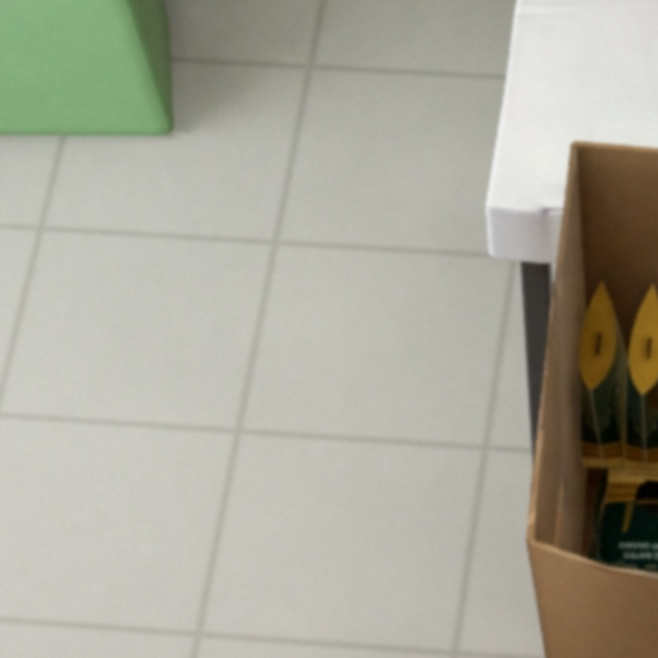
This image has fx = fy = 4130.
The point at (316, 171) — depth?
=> 5.26 metres.
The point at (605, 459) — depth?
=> 4.23 metres.
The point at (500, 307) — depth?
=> 5.10 metres.
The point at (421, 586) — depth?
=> 4.84 metres.
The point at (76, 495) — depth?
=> 4.96 metres.
